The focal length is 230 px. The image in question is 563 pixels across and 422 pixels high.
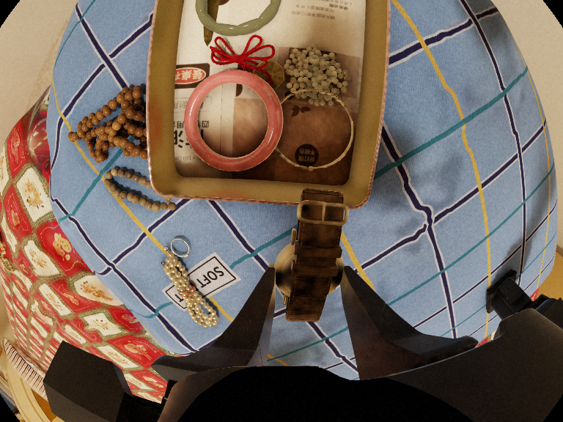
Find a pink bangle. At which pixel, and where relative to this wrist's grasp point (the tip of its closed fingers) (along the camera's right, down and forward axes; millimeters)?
(270,96), offset (-20, -114, 22)

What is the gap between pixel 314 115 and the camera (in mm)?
171

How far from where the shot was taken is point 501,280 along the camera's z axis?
23.0cm

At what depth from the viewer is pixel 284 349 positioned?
275mm

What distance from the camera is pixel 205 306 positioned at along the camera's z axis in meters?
0.238

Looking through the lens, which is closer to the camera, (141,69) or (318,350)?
(141,69)

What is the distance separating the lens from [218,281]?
0.781 ft

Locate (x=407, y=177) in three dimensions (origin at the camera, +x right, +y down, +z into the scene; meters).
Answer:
(0.117, -0.031, 0.190)

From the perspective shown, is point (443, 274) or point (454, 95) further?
point (443, 274)

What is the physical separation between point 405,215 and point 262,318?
179 millimetres

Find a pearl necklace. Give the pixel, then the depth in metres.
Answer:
[182,285], 0.225 metres

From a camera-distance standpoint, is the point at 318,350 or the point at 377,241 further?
the point at 318,350

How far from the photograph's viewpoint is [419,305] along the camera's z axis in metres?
0.248

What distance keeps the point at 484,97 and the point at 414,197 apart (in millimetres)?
133

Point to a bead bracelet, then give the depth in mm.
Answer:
(144, 200), 193 mm

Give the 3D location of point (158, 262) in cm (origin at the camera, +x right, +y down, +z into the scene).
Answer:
(-13.8, 5.8, 23.0)

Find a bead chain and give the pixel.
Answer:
(315, 72)

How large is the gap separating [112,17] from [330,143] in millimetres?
242

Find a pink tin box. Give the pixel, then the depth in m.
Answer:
(354,191), 0.173 m

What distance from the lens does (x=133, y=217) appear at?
0.204 meters

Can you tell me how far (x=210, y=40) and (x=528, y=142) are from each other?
14.19 inches

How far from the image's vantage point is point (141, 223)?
207 mm

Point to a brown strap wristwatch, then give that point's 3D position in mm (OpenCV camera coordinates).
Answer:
(304,284), at (11, 34, 104)
